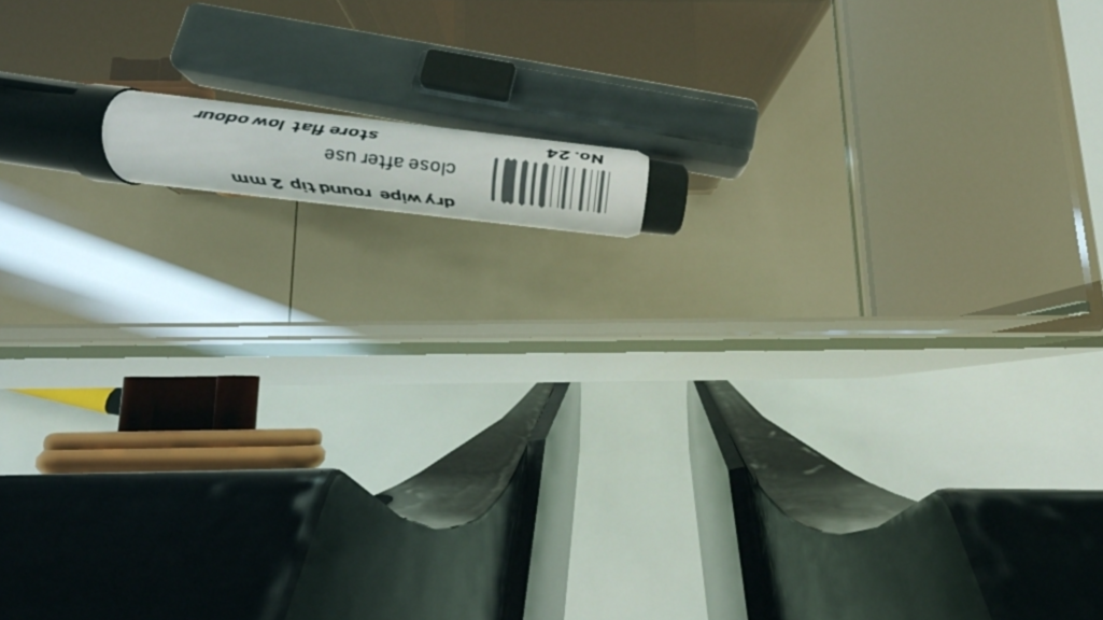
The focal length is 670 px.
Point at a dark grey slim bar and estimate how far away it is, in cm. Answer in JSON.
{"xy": [496, 95], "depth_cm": 11.6}
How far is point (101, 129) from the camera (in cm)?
10.9
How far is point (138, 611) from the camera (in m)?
0.030
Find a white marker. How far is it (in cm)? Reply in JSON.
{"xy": [555, 187], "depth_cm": 11.1}
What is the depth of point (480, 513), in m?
0.069
